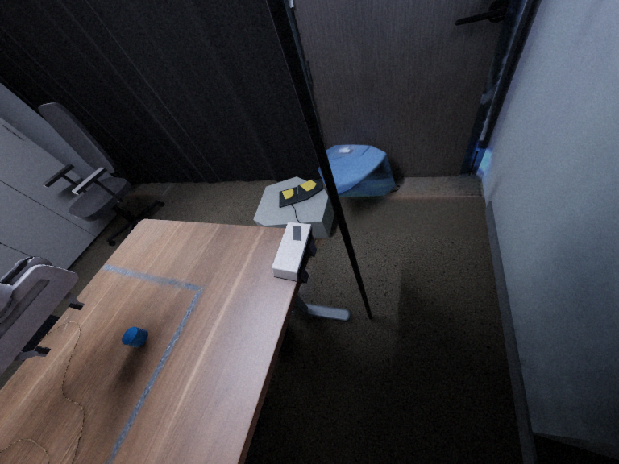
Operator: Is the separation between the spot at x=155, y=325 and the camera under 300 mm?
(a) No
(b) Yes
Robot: a
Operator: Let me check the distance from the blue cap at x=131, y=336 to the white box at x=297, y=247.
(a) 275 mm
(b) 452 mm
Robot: b
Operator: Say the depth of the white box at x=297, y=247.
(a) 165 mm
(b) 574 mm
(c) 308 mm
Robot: b
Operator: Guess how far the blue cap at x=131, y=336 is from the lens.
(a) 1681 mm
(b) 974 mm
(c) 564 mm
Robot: c
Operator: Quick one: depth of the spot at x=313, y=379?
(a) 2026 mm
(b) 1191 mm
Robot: b
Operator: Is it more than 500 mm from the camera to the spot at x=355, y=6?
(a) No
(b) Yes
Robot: b
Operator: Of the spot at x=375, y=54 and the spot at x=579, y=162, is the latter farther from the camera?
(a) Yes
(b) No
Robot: b
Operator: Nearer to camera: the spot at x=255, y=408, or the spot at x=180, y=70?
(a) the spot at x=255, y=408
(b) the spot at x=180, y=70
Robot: a
